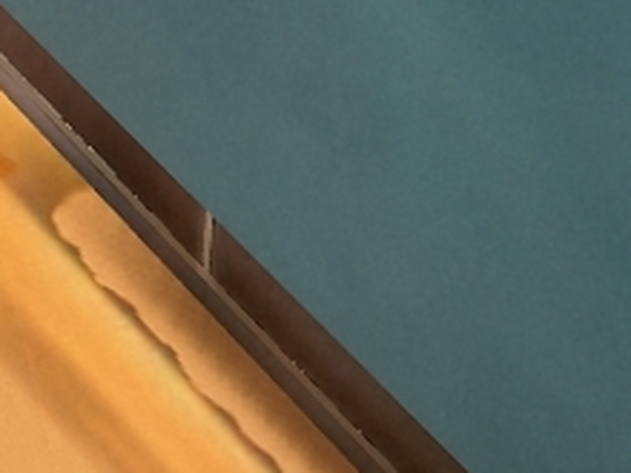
**Which is closer to the camera if you compare the spot at column 73, row 242 and the spot at column 448, row 319? Answer in a sentence.**
Between the spot at column 73, row 242 and the spot at column 448, row 319, the one more in the foreground is the spot at column 448, row 319.

**Give the depth of the spot at column 609, row 27 relative to the camera. Answer in a sentence.**
Relative to the camera, the spot at column 609, row 27 sits at a depth of 43.2 centimeters.

**How far from the camera would you say the spot at column 130, row 296 is? Answer in a sentence.**
The range from the camera to the spot at column 130, row 296 is 59.8 centimeters.

**Tell me how far into the scene the spot at column 388, row 460 sits, measured from the camera. Answer in a sentence.**
The range from the camera to the spot at column 388, row 460 is 56.5 centimeters.

**Find the depth of the spot at column 1, row 202. Answer in a sentence.**
The spot at column 1, row 202 is at a depth of 61.3 centimeters.

**Has the spot at column 620, row 262 got more than 90 centimeters of space between it and the camera? Reply YES or NO.**
NO

